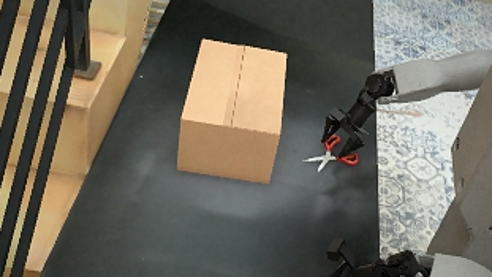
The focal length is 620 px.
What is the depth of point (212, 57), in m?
1.66
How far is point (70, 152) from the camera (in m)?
1.50
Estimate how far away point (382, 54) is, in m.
3.54
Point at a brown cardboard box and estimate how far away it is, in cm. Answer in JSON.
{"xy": [233, 91], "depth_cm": 157.7}
